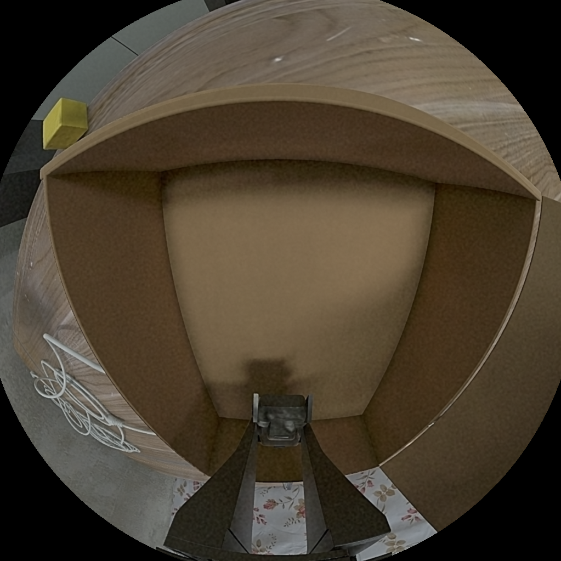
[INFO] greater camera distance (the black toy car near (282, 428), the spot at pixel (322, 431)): the spot at pixel (322, 431)
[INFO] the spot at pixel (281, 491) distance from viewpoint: 0.362 m
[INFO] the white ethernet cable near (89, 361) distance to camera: 0.100 m
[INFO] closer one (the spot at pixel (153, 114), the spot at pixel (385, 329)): the spot at pixel (153, 114)
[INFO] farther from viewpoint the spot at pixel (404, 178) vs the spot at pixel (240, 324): the spot at pixel (240, 324)
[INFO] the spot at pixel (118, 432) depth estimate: 0.255 m
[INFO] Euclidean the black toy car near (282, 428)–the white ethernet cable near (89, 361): 0.150 m
